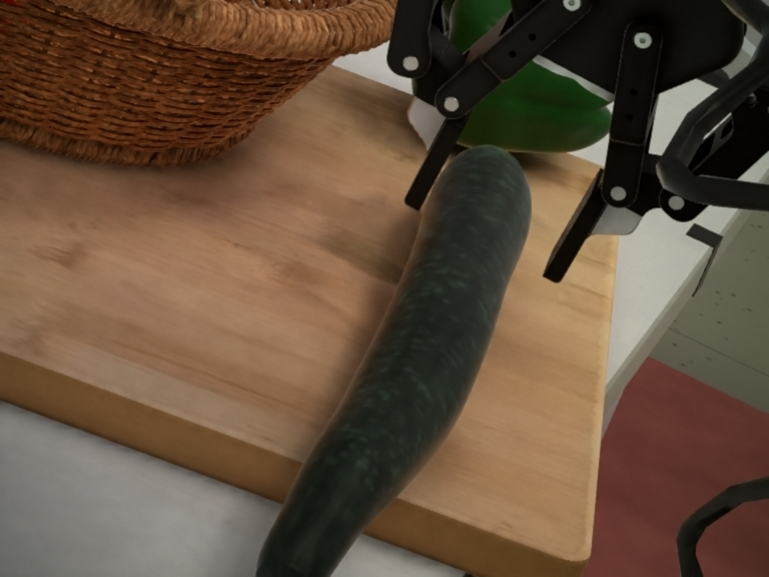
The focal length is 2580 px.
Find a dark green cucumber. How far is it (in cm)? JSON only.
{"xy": [371, 441], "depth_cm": 78.7}
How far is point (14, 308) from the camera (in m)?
0.859
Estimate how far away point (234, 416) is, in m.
0.845
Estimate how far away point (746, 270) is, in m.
2.580
